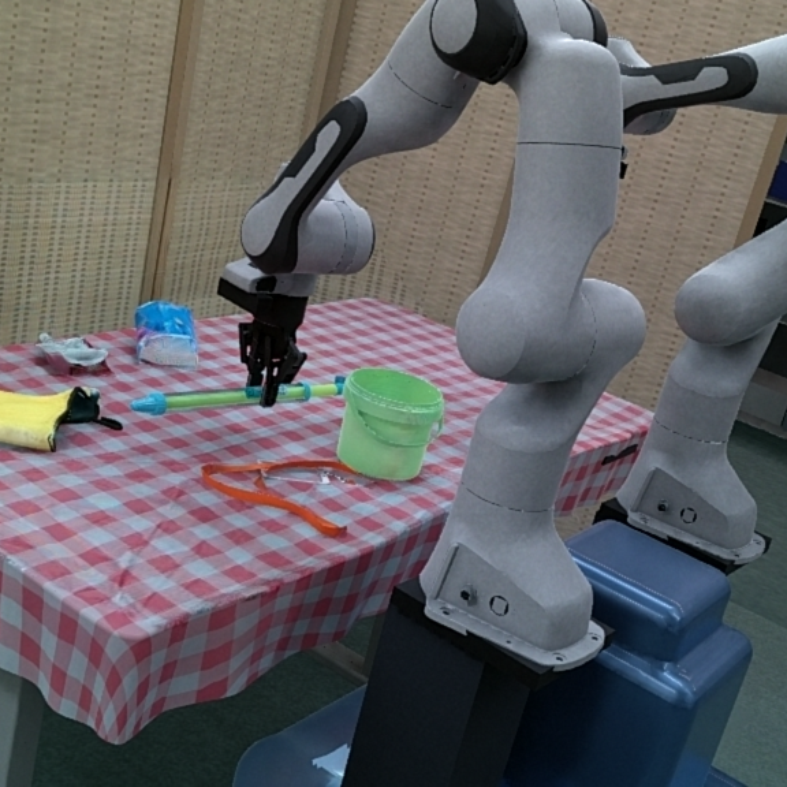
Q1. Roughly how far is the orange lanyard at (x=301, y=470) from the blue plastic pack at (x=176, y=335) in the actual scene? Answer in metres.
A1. approx. 0.39 m

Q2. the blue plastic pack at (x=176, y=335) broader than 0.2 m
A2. nope

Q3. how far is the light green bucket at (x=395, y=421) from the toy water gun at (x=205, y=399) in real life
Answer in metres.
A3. approx. 0.26 m

